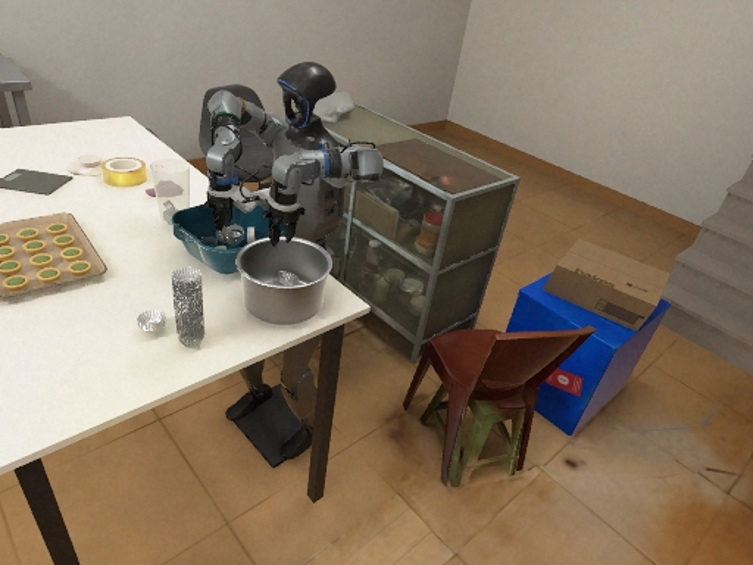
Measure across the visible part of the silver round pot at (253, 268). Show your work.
Actual size ≈ 18.5 cm
Edge pixels: (241, 281), (326, 281)
Apparent size = 326 - 241 = 85 px
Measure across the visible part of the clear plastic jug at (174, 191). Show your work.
Actual size ≈ 8.8 cm
Edge pixels: (155, 196), (189, 188)
Apparent size = √((189 - 155)² + (196 - 188)²) = 35 px
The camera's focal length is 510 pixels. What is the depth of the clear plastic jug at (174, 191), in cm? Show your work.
Distance from the camera = focal length × actual size / apparent size = 510 × 8.8 / 35 = 128.2 cm
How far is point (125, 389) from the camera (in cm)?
94.9
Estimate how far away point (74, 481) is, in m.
1.636
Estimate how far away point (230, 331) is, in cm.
111.6
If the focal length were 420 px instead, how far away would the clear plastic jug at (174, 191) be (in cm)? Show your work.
Distance from the camera = focal length × actual size / apparent size = 420 × 8.8 / 35 = 105.6 cm
